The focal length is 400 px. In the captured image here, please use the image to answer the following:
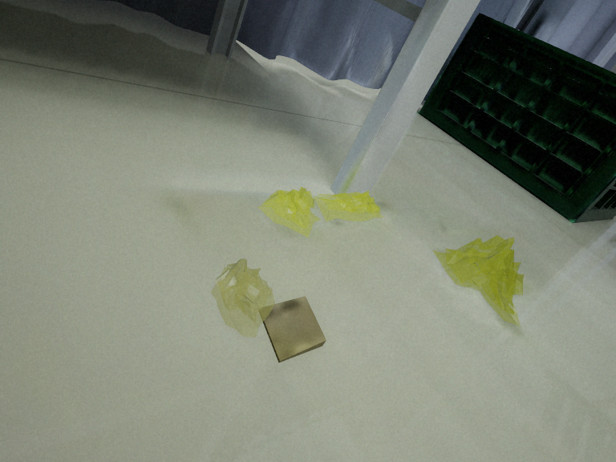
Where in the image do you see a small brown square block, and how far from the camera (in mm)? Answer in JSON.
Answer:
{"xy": [294, 324], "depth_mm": 291}

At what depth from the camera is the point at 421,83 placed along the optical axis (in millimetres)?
436

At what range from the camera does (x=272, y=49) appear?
854 millimetres

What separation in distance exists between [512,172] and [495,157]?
0.06 metres

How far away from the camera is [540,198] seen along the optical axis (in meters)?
0.96

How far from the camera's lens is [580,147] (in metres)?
0.91

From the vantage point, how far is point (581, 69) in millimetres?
889

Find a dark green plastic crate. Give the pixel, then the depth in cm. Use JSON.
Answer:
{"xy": [549, 116], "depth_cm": 95.8}

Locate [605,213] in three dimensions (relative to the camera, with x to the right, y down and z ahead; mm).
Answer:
(781, -45, 1043)

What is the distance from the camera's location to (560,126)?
942mm

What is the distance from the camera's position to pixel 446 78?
1.13m

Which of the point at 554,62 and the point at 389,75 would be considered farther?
the point at 554,62

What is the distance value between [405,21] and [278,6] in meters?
0.37

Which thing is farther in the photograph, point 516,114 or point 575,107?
point 516,114

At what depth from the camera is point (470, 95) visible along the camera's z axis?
1103mm

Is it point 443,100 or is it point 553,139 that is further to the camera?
point 443,100

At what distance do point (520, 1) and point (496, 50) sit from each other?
38.2cm

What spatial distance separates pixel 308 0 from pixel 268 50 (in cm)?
15.7

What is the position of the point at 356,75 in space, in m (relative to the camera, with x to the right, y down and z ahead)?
(0.129, -0.412, 1.054)
